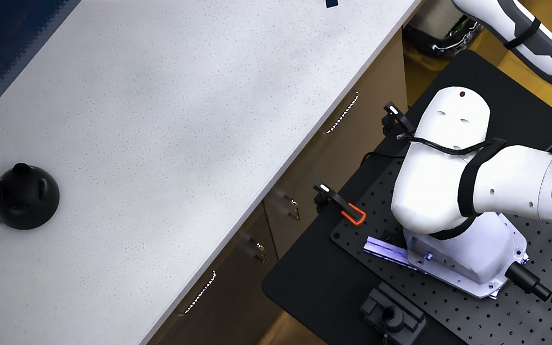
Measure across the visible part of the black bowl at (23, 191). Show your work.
Actual size ~ 11.6 cm
Opposite edges: (29, 164), (29, 229)
Size in the image = 229 - 164 = 65 px
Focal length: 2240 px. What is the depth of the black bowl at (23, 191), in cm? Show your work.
Distance from the camera = focal length * actual size / size in the image = 2240 * 11.6 / 65 = 399.8 cm
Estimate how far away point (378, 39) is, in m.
4.089
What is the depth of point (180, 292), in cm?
395.6
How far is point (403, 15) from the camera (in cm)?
410.7
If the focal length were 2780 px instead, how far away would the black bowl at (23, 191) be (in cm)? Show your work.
Distance from the camera = focal length * actual size / size in the image = 2780 * 11.6 / 65 = 496.1 cm
